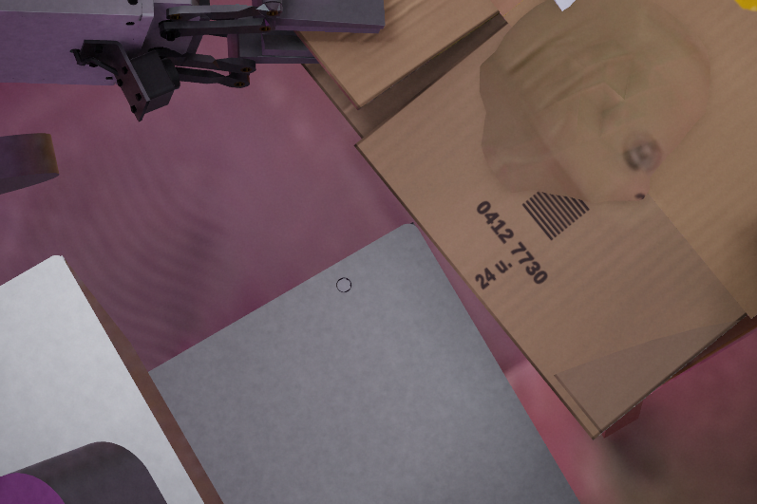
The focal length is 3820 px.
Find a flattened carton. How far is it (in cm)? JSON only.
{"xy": [604, 92], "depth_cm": 200.8}
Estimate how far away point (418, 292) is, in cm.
247.2
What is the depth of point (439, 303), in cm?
247.0
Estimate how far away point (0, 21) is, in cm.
192.0
